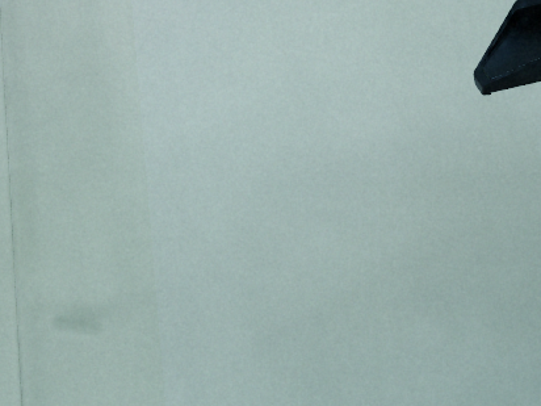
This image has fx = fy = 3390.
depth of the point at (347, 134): 100.0 centimeters
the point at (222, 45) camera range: 102.2 centimeters
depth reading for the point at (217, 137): 100.2 centimeters
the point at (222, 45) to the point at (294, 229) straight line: 7.2 centimeters
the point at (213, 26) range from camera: 102.6 centimeters
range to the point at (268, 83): 101.3 centimeters
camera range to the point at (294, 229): 98.1 centimeters
